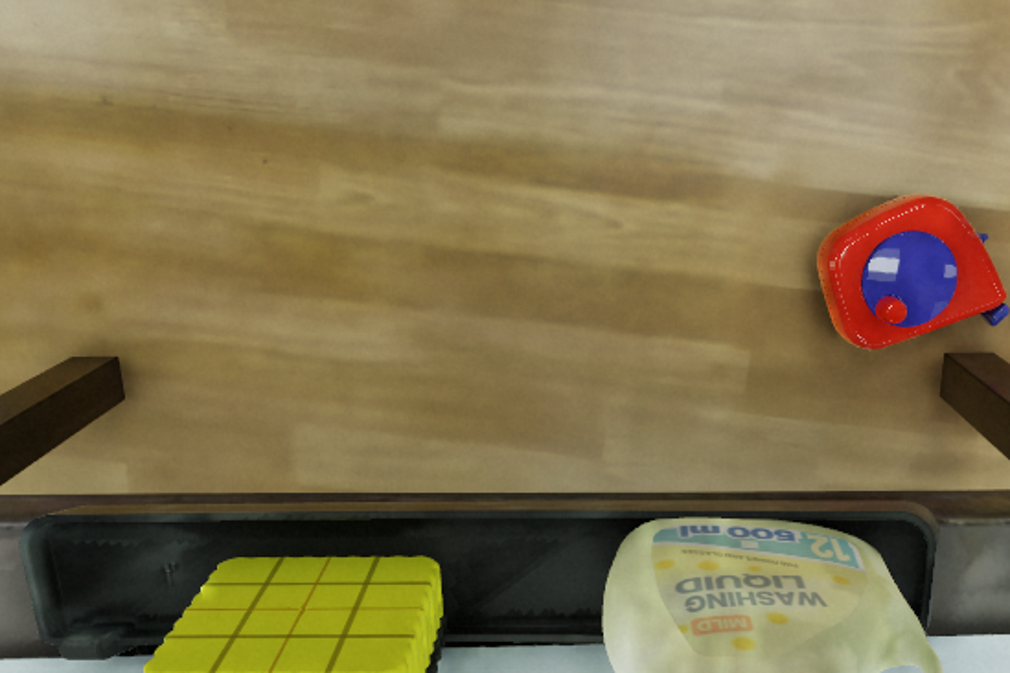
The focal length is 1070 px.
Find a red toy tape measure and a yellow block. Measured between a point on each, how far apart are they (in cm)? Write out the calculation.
Red toy tape measure: at (928, 267), depth ~ 39.0 cm
Yellow block: at (302, 620), depth ~ 22.0 cm
Offset across the image ~ 21.0 cm
Depth offset = 39.0 - 22.0 = 17.0 cm
Straight-line distance = sqrt(offset across the image**2 + depth offset**2) = sqrt(21.0**2 + 17.0**2) = 27.0 cm
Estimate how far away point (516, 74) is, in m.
0.401
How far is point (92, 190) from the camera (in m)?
0.419
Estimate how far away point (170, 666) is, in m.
0.204
